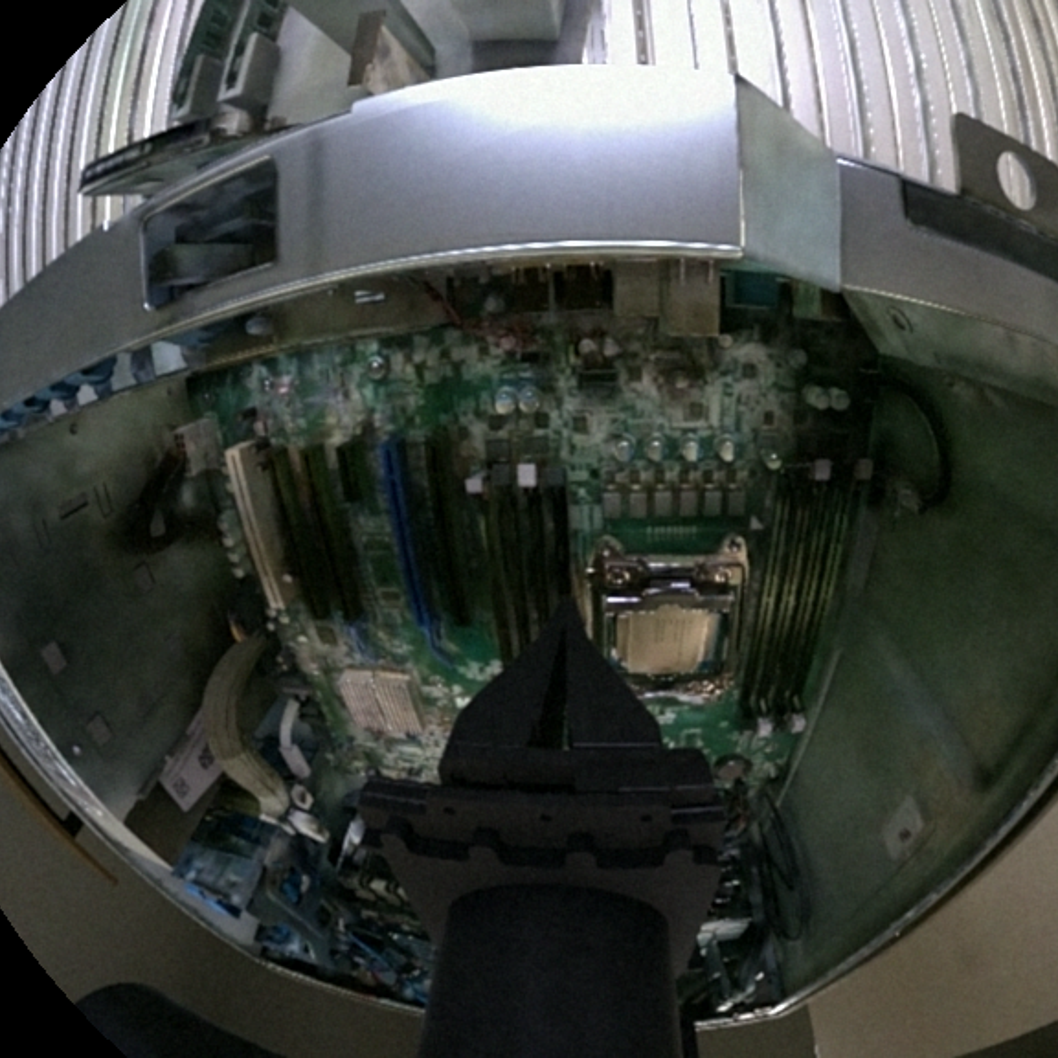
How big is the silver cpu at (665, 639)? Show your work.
Actual size ≈ 4.9 cm
Endpoints: (617, 639), (717, 639)
Size in pixels = 717 − 617 = 100 px
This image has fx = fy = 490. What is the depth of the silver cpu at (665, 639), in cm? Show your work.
Depth = focal length × actual size / size in pixels = 490 × 4.9 / 100 = 24.0 cm
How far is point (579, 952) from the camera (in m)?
0.069
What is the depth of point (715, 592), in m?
0.220
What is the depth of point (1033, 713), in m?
0.094
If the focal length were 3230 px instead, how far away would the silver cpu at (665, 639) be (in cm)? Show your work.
Depth = focal length × actual size / size in pixels = 3230 × 4.9 / 100 = 158.3 cm
